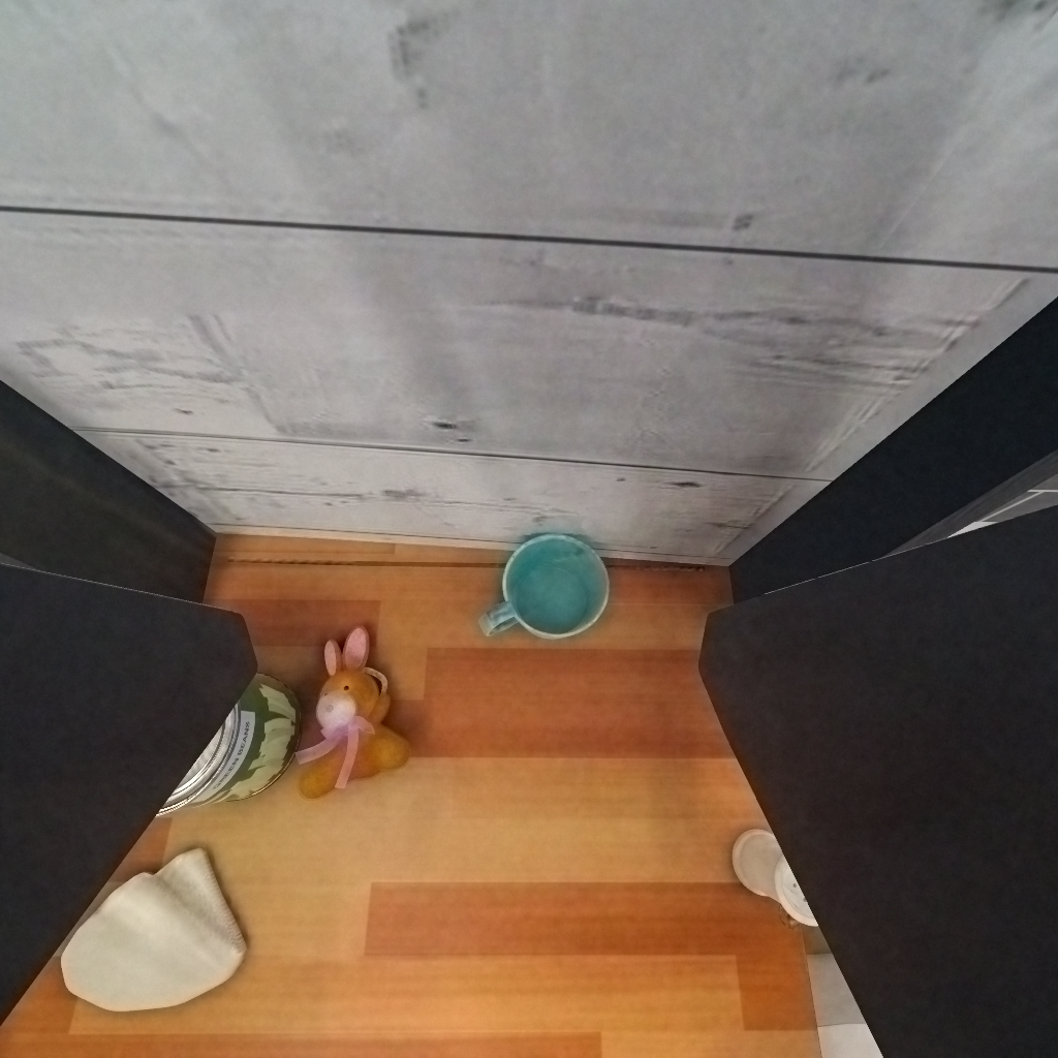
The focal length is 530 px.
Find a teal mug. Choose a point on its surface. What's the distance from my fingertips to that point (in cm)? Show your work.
Where the fingertips would meet: at (476, 639), depth ~ 8.7 cm
Teal mug: at (561, 580), depth ~ 33.0 cm
Forward = object depth - fingertip depth = 33.0 - 8.7 = 24.3 cm
Right of the fingertips ~ 2.9 cm
Down from the fingertips ~ 1.4 cm
Total distance = sqrt(forward**2 + right**2 + down**2) = sqrt(24.3**2 + 2.9**2 + 1.4**2) = 24.5 cm
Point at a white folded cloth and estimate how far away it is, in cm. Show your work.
Position in the image: (151, 936)
Edges: (120, 886), (177, 1005)
Apparent size = sqrt((177 - 120)**2 + (1005 - 886)**2) = 132 px
Real size ~ 6.1 cm
Depth = focal length * real size / apparent size = 530 * 6.1 / 132 = 24.5 cm
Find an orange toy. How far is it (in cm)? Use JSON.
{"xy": [365, 743], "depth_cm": 27.2}
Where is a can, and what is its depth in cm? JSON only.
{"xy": [269, 745], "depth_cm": 25.9}
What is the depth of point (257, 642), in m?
0.315
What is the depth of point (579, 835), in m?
0.281
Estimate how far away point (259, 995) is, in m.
0.253
